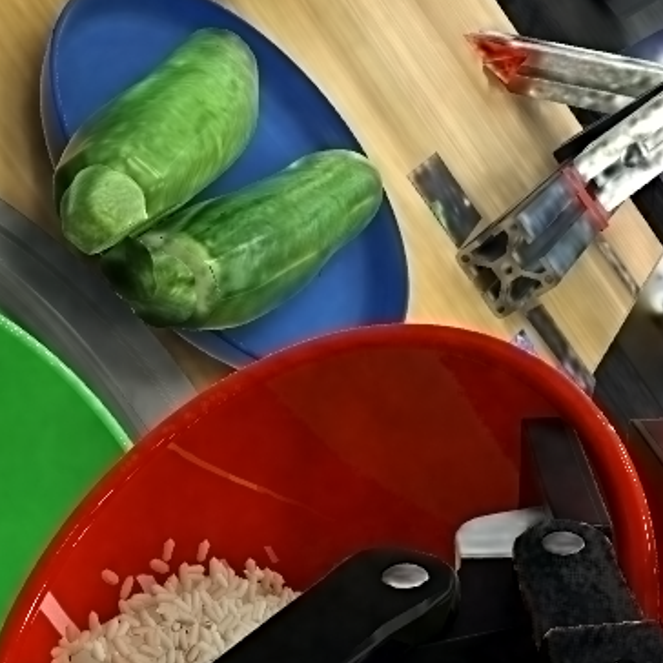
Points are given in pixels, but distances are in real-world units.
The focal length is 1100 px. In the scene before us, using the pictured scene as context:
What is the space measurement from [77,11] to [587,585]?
0.354 m

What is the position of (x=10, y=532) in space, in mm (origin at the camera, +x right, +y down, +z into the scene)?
(-73, 45, 259)

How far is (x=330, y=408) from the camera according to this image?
0.206 meters

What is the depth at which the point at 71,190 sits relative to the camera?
0.300 metres

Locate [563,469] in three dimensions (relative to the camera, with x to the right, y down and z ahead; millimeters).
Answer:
(31, 19, 149)

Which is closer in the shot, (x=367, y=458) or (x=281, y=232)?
(x=367, y=458)

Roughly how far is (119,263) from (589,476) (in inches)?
8.03

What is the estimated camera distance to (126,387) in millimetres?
348

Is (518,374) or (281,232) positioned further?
(281,232)

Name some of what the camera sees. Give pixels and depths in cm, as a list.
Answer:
- green zucchini [316,214]: 39.5 cm

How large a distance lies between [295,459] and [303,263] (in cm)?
17.4

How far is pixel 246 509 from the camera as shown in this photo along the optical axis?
21.3 cm

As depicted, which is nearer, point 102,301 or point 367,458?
point 367,458

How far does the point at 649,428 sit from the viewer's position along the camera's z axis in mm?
162

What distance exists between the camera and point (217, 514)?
211 mm

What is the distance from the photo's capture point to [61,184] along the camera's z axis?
0.313m

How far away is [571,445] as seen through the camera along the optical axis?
156 millimetres

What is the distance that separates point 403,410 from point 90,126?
0.577ft
